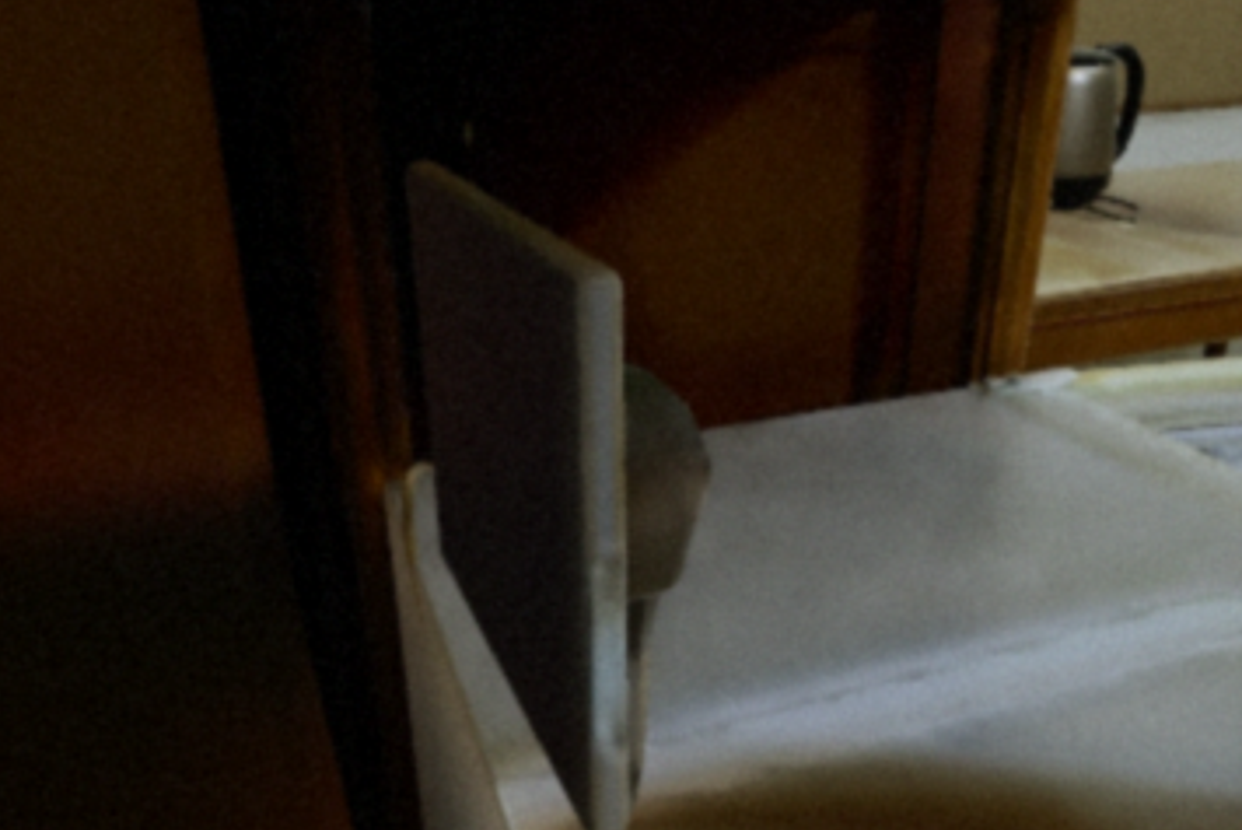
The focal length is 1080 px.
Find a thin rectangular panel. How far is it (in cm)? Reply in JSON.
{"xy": [544, 404], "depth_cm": 16.7}
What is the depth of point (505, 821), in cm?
36.7
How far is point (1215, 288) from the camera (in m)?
1.165
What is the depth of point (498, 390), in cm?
19.3
